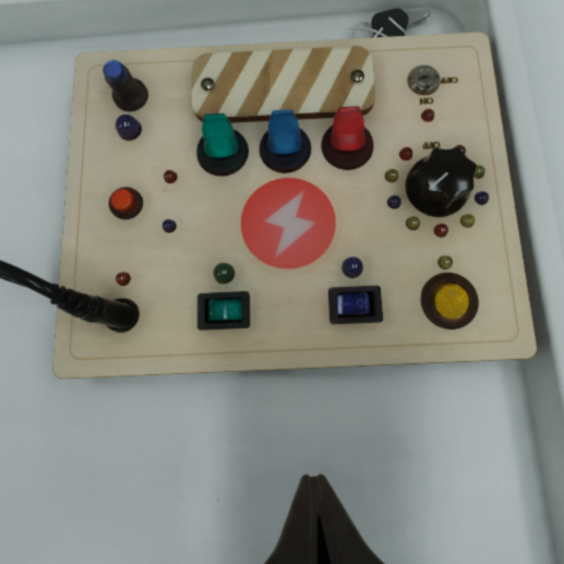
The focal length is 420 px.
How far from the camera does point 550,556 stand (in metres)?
0.177

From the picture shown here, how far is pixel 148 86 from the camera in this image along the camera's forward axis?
0.193 m

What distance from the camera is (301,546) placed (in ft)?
0.232

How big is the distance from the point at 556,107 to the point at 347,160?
0.430 ft

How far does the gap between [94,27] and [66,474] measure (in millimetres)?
226

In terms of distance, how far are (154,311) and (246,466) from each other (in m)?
0.081

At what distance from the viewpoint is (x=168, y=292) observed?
0.176 metres

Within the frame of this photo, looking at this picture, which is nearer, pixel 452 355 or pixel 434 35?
pixel 452 355

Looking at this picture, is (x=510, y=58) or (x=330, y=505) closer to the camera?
(x=330, y=505)

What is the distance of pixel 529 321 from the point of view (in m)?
0.165

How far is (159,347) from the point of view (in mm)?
172

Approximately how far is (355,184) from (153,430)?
143 mm

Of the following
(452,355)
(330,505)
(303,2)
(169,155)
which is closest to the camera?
(330,505)

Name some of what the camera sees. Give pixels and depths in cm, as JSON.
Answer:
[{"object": "wooden button board", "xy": [254, 167], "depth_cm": 18.3}, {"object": "keys", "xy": [387, 22], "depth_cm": 21.6}, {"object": "black cable plug", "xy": [122, 312], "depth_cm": 16.5}]

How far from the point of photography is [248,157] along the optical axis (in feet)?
0.605

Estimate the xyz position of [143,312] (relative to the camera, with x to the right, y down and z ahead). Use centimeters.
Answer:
(-5.7, 1.2, 17.5)

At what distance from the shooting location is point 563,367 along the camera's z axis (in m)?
0.167

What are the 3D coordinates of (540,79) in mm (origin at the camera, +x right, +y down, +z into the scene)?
(140, -110, 220)
